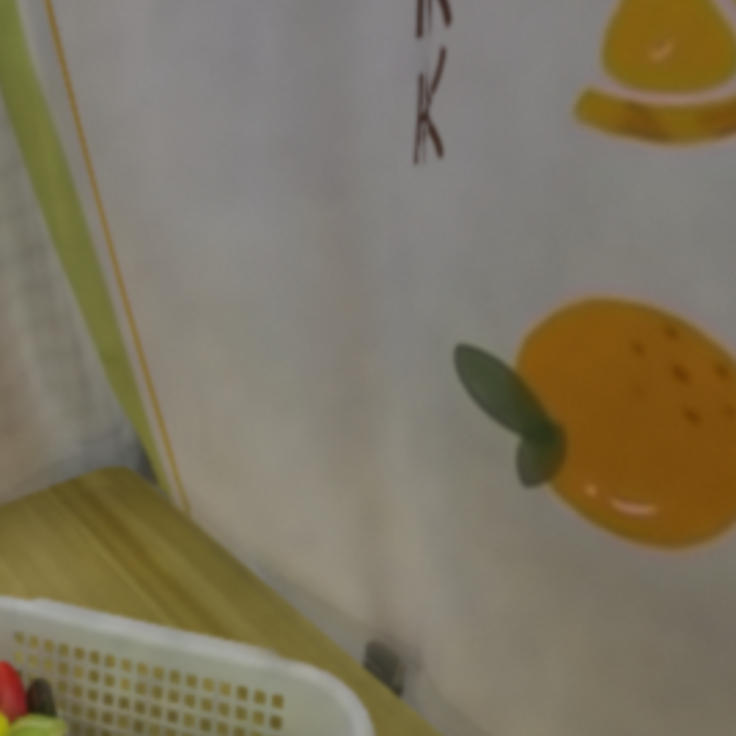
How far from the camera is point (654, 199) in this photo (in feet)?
0.98

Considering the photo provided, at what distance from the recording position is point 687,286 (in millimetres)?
306

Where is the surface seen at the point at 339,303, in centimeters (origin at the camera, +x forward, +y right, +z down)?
(46.6, -2.0, -3.3)

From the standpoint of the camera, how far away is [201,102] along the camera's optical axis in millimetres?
464

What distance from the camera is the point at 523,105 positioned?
0.32 m

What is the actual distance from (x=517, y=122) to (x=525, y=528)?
171 millimetres

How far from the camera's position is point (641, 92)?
287 millimetres

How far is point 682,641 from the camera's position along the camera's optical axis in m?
0.35

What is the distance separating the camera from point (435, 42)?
0.34 metres

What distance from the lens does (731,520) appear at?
1.059 feet

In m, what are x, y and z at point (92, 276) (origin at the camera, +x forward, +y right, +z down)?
(0.640, -0.218, -0.071)

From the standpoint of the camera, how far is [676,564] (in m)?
0.34

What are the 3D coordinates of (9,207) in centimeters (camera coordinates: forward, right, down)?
(62.9, -28.1, -12.4)

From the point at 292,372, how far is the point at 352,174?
0.442 feet
